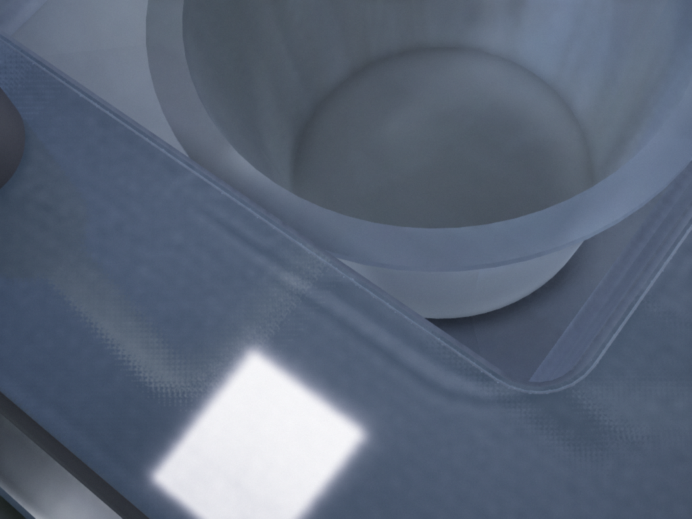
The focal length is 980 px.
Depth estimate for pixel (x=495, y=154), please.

Approx. 48.8cm

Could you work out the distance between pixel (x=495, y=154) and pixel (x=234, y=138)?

Approx. 15.1cm

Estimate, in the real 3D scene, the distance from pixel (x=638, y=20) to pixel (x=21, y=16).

Approx. 34.0cm

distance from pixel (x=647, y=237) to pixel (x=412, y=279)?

Approx. 13.8cm

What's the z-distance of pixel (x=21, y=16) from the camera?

Approx. 55.5cm

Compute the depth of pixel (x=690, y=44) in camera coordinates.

Approx. 35.9cm

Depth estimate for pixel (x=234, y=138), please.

Approx. 39.6cm

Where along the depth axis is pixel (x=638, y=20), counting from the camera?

Approx. 41.3cm

